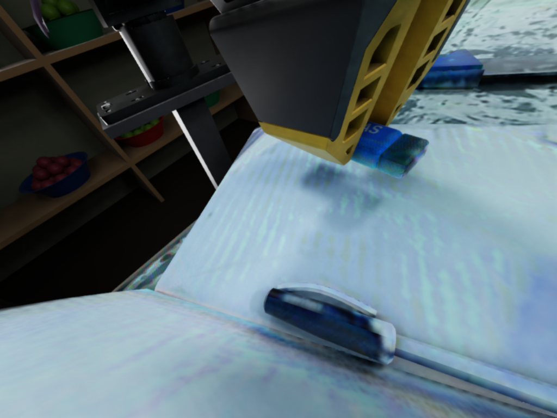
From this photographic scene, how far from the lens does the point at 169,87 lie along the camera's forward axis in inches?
10.40

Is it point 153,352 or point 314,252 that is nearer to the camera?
point 153,352

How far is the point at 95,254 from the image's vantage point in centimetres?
124.4

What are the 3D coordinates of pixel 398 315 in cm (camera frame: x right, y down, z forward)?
(4.0, 3.6, 7.3)

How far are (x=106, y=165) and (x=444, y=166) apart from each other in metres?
1.569

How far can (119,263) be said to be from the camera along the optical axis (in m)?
1.166

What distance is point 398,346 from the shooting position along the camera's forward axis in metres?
0.063

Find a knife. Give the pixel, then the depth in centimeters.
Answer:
[451,64], 17.8 centimeters

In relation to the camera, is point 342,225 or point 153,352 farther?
point 342,225

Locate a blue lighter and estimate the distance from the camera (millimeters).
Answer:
(377, 139), 95 millimeters

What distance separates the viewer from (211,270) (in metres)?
0.099

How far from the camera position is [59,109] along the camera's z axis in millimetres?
1182

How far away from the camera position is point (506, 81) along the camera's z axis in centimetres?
17.7

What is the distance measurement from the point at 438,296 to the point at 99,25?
1540 millimetres

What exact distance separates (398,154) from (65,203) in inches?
57.99

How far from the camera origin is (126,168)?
3.994 ft

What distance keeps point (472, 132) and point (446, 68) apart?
0.302 feet

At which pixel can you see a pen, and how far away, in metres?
(496, 378), 0.055 metres

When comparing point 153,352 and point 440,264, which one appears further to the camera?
point 440,264

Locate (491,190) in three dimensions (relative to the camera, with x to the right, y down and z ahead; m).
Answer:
(0.095, -0.008, 0.097)
